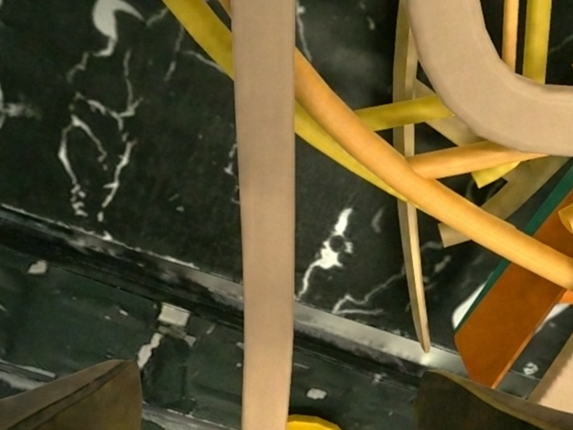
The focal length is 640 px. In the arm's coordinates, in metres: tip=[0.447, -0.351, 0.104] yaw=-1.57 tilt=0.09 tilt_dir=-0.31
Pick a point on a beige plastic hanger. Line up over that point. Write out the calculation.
Beige plastic hanger: at (563, 124)
Going straight down, the gripper lands at: (280, 239)
Offset right in the image ~ 0.056 m
Offset up in the image ~ 0.026 m
Image right, in the arm's axes = (cos(yaw), sin(yaw)) = (cos(-1.57), sin(-1.57)) = (0.001, -1.000)
Image up, in the arm's axes = (-sin(yaw), cos(yaw)) = (1.000, 0.001)
Move = offset right * image right + offset up * image up = 0.056 * (0.001, -1.000) + 0.026 * (1.000, 0.001) = (0.026, -0.056) m
Goal = tip + move = (0.447, -0.351) + (0.026, -0.056) = (0.473, -0.407) m
Length of the move = sqrt(0.026**2 + (-0.056)**2) = 0.062 m
Lined up before the move (within 0.02 m)? 0.062 >= 0.02, so no
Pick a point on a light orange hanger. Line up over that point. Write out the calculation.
Light orange hanger: at (506, 241)
Going straight down, the gripper lands at: (280, 239)
Offset right in the image ~ 0.056 m
Offset up in the image ~ -0.009 m
Image right, in the arm's axes = (cos(yaw), sin(yaw)) = (cos(-1.57), sin(-1.57)) = (0.001, -1.000)
Image up, in the arm's axes = (-sin(yaw), cos(yaw)) = (1.000, 0.001)
Move = offset right * image right + offset up * image up = 0.056 * (0.001, -1.000) + (-0.009) * (1.000, 0.001) = (-0.009, -0.056) m
Goal = tip + move = (0.447, -0.351) + (-0.009, -0.056) = (0.438, -0.407) m
Length of the move = sqrt((-0.009)**2 + (-0.056)**2) = 0.057 m
Lined up before the move (within 0.02 m)? 0.057 >= 0.02, so no
